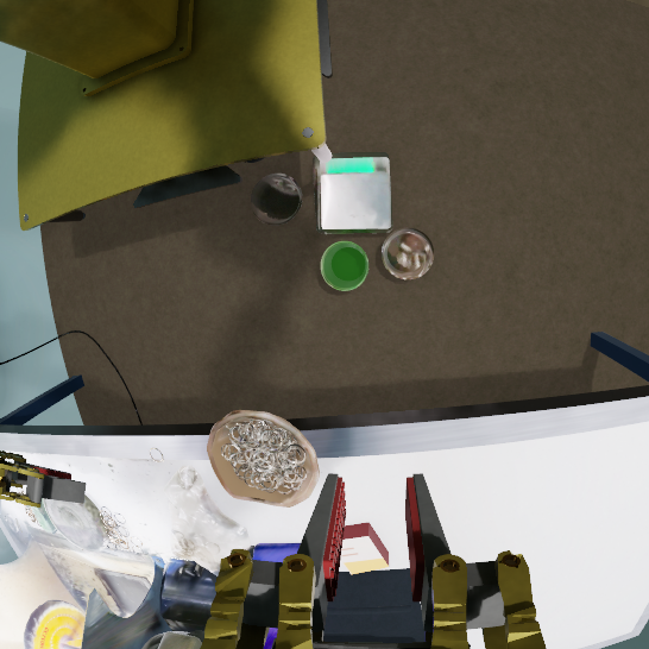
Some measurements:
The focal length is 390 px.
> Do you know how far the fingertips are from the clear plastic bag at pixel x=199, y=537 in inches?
14.5
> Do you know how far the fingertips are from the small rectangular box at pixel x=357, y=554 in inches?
10.9
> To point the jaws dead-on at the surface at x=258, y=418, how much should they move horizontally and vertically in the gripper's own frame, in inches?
left: 4.2, down: 1.2
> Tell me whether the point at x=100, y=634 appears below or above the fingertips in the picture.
below
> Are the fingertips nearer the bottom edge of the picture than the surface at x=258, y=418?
yes
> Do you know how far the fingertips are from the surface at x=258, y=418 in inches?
7.8
